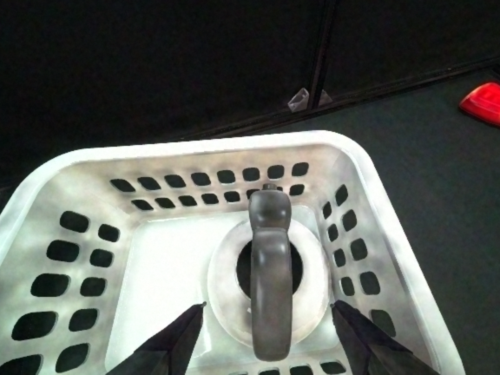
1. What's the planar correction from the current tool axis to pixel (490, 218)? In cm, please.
right 28.5 cm, then down 3.4 cm
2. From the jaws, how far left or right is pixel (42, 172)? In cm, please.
left 17.6 cm
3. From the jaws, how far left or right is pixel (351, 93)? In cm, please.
right 14.6 cm
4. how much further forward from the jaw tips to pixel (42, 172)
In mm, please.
78 mm
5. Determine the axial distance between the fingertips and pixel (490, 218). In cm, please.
15.7 cm
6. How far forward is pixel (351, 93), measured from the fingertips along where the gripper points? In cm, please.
31.0 cm
